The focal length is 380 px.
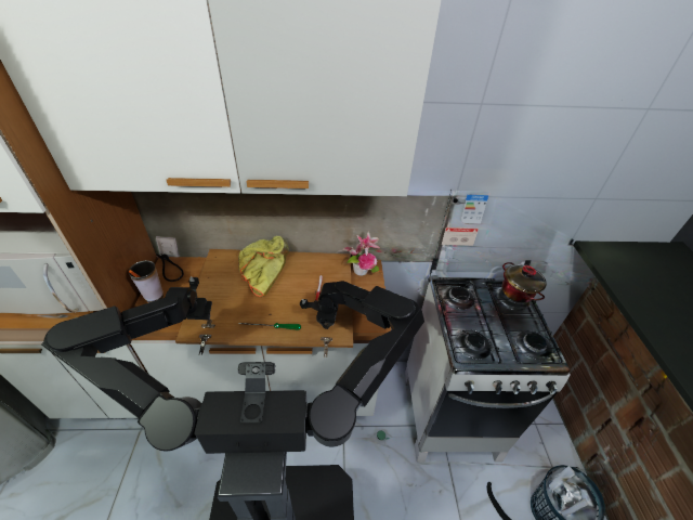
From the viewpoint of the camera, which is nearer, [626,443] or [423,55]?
[423,55]

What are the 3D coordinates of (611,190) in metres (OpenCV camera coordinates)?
(1.113, -0.294, 1.578)

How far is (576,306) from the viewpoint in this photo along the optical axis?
2077mm

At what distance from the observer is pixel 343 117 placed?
1.016m

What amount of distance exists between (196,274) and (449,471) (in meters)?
1.626

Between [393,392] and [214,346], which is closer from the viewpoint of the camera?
[214,346]

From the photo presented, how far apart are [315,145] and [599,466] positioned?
6.879 ft

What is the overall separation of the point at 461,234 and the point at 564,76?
2.275 feet

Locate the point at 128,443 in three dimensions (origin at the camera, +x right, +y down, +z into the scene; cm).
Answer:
(-116.7, 98.2, 200.7)

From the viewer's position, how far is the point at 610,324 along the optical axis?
71.99 inches

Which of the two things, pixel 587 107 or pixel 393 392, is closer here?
pixel 587 107

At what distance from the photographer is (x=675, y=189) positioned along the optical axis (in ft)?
5.191

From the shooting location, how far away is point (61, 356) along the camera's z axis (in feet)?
3.132

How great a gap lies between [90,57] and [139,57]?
0.379 feet

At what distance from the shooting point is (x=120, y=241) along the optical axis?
4.726 feet

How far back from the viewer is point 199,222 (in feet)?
5.408

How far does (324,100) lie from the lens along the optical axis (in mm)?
984
